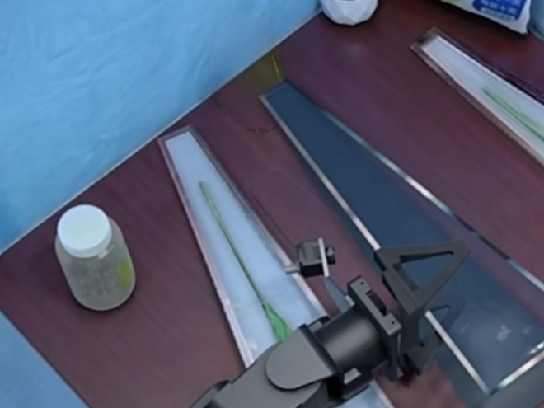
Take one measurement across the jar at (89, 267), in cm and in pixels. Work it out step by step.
Actual size ≈ 6.1 cm
Endpoints: (65, 276), (129, 255)
Size in the image = √((129 − 65)² + (276 − 255)²) = 67 px
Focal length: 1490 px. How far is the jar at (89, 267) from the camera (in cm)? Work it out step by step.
Depth = focal length × actual size ÷ size in the image = 1490 × 6.1 ÷ 67 = 135.7 cm
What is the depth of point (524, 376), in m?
1.390
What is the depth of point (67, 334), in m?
1.419
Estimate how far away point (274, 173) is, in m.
1.491
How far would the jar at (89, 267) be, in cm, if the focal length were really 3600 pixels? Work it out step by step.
Depth = focal length × actual size ÷ size in the image = 3600 × 6.1 ÷ 67 = 327.8 cm
